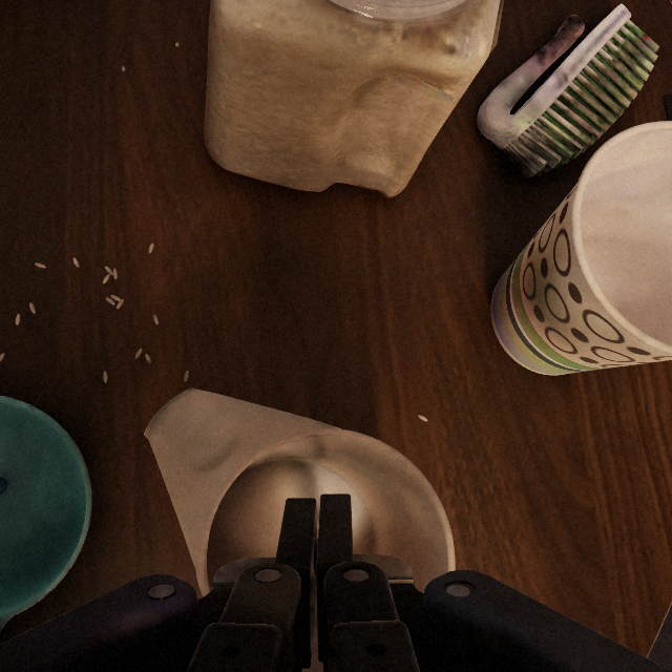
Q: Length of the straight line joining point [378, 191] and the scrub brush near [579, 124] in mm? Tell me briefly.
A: Estimated: 110 mm.
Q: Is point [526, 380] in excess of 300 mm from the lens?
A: yes
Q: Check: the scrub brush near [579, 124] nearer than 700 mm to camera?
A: yes
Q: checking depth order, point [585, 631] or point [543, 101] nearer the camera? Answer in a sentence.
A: Point [585, 631] is the nearer one.
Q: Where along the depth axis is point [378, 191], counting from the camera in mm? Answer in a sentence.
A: The camera is 386 mm from point [378, 191].
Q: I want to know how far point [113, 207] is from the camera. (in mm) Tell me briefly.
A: 360 mm, roughly.
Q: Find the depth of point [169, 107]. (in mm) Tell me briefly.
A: Roughly 376 mm.
